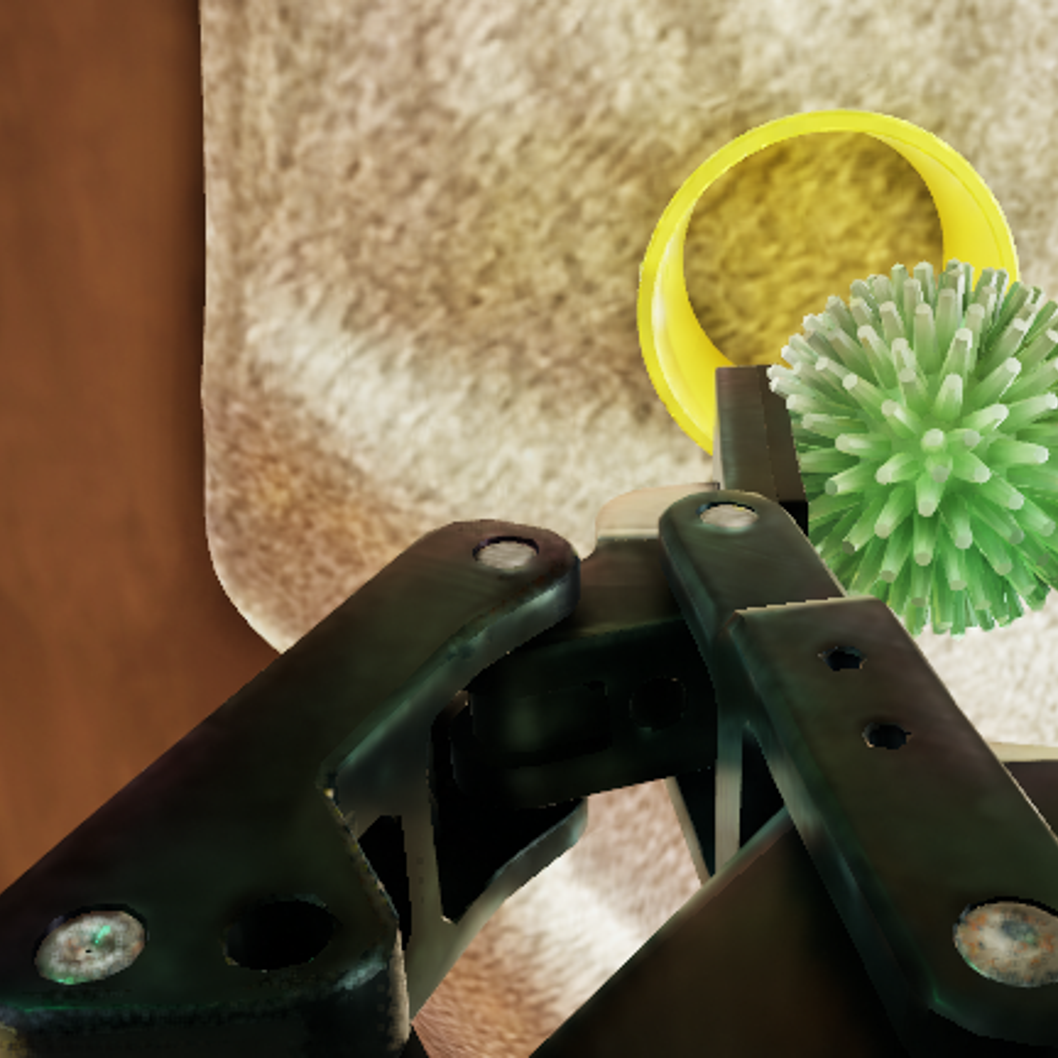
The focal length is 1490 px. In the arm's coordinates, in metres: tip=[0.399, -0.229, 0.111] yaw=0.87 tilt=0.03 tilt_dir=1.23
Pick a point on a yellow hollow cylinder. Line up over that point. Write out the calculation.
Yellow hollow cylinder: at (674, 353)
Where the gripper would land: (811, 237)
Offset right in the picture ≈ -0.025 m
Offset up in the picture ≈ -0.014 m
Picture right, in the arm's axes = (cos(yaw), sin(yaw)) = (cos(0.87), sin(0.87)) = (0.645, 0.764)
Picture up, in the arm's axes = (-sin(yaw), cos(yaw)) = (-0.764, 0.645)
Move = offset right × picture right + offset up × picture up = -0.025 × (0.645, 0.764) + (-0.014) × (-0.764, 0.645) = (-0.005, -0.028) m
Goal = tip + move = (0.399, -0.229) + (-0.005, -0.028) = (0.394, -0.257) m
Length of the move = √((-0.005)² + (-0.028)²) = 0.028 m
Lined up before the move (within 0.02 m)? 0.028 ≥ 0.02, so no
